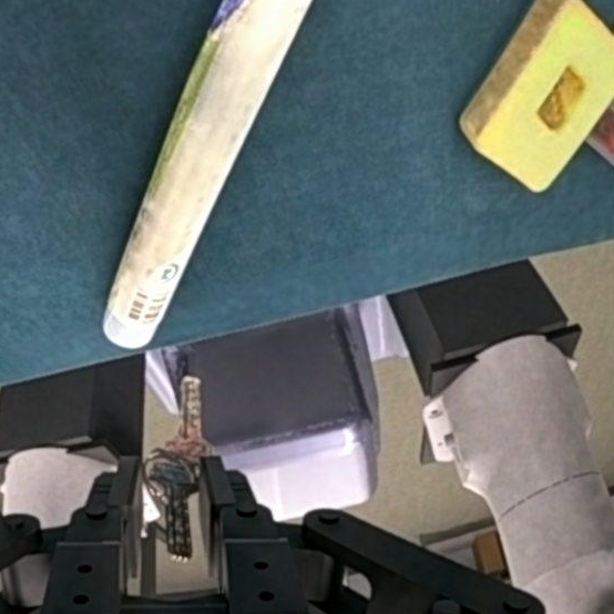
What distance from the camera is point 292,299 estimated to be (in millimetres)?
367

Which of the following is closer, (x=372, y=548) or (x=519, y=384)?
(x=372, y=548)

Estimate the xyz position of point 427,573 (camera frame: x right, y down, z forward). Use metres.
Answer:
(0.025, 0.049, 0.084)

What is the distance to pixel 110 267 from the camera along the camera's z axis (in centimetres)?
31.2

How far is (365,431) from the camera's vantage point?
486mm

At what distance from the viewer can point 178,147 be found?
0.761 ft

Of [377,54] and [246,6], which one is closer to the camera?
[246,6]

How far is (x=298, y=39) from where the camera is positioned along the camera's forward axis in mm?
236

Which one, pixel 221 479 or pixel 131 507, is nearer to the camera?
pixel 131 507

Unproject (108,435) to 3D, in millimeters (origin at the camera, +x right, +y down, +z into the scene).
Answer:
(-216, 141, 500)

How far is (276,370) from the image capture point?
53.6 cm

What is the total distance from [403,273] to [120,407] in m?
0.378

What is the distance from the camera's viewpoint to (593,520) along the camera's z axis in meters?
0.339

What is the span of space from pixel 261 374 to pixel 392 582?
0.458 m

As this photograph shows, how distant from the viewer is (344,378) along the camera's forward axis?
1.694 ft

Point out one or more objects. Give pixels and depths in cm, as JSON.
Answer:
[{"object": "yellow block", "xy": [512, 124], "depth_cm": 25.9}, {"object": "silver keys", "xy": [177, 467], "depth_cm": 14.6}, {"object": "long white cylinder", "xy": [188, 195], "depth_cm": 24.6}]

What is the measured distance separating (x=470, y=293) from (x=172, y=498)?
1.408ft

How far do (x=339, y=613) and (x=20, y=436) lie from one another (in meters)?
0.489
